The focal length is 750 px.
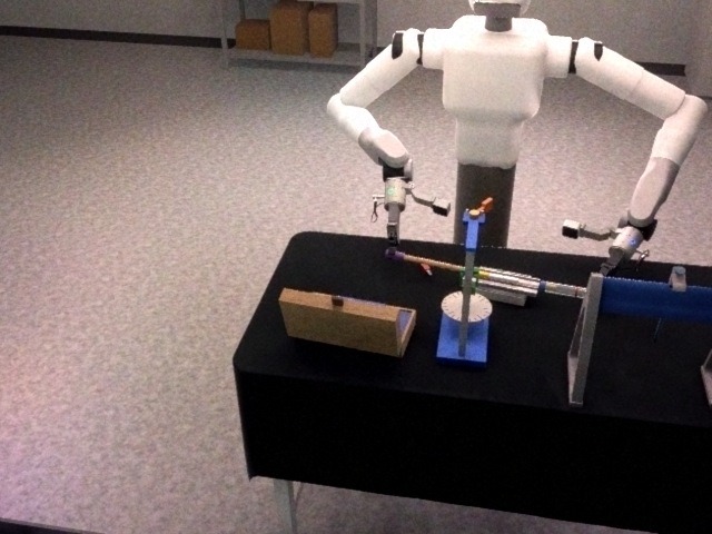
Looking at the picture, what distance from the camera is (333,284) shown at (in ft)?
6.228

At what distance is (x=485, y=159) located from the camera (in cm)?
209.0

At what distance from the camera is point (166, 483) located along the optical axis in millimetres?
2308

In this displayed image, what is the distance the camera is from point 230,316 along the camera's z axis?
9.820 feet

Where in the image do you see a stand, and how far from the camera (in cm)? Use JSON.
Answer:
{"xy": [463, 344], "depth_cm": 160.9}

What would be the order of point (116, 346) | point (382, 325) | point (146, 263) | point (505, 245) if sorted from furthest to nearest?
1. point (146, 263)
2. point (116, 346)
3. point (505, 245)
4. point (382, 325)

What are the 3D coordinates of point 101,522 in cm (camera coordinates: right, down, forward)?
(-74.8, 75.1, 219.4)

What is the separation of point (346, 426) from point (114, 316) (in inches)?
64.93

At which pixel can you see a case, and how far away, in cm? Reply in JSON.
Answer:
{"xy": [310, 323], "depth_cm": 161.4}

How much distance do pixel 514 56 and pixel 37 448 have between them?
75.09 inches

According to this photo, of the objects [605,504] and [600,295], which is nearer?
[600,295]

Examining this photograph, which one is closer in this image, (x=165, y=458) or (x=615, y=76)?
(x=615, y=76)

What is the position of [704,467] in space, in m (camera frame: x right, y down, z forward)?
(0.718, 0.414, 1.536)

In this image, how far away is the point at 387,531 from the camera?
2154 millimetres

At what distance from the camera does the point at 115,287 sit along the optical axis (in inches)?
124.76

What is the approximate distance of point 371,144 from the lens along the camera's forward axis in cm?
203.2

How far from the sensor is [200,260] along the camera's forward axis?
3.328 meters

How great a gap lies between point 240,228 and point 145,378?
3.465 ft

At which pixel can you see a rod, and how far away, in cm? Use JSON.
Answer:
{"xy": [398, 256], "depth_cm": 188.7}

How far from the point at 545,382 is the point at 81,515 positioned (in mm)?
1454
